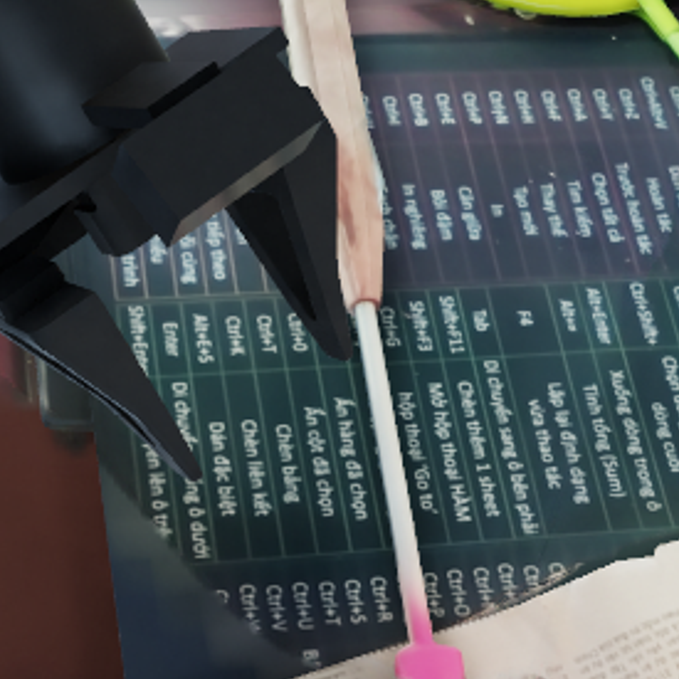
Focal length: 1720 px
The distance between the camera and the spot at (154, 672) comes out to 0.577 m.
In this image, the depth of the spot at (119, 307) is roughly 0.656 m.
Comparing the spot at (549, 499) and the spot at (435, 18), the smaller distance from the camera belongs to the spot at (549, 499).
The distance from the camera to the spot at (406, 77) is 0.739 m.
